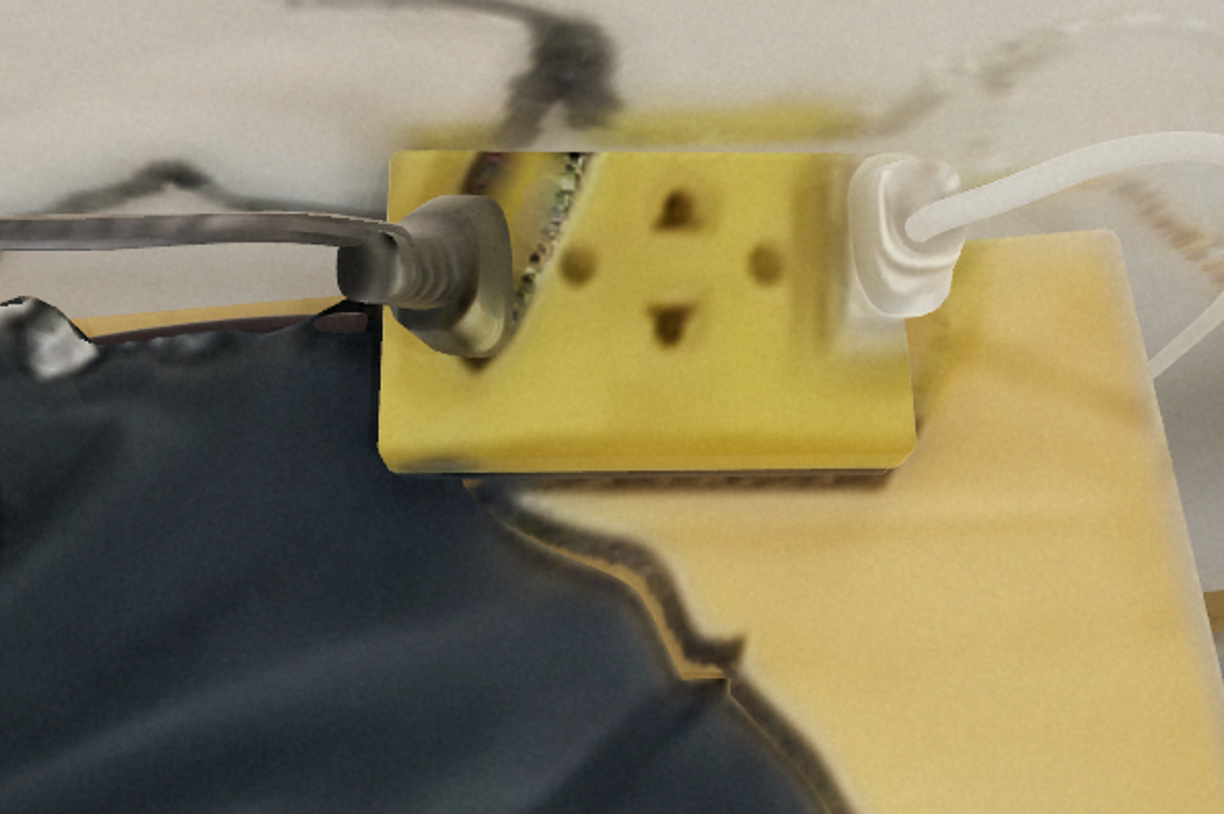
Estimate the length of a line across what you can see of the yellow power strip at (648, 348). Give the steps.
Real span ≈ 6.2 cm
Edge pixels: (648, 152), (648, 476)
Span in pixels = 476 − 152 = 324 px
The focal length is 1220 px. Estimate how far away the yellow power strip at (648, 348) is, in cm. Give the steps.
Distance = focal length × real span ÷ span in pixels = 1220 × 6.2 ÷ 324 = 23.3 cm
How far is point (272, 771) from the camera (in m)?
0.209
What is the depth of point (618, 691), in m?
0.218
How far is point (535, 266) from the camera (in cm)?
22.4
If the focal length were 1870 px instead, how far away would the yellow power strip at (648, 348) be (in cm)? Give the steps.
Distance = focal length × real span ÷ span in pixels = 1870 × 6.2 ÷ 324 = 35.8 cm
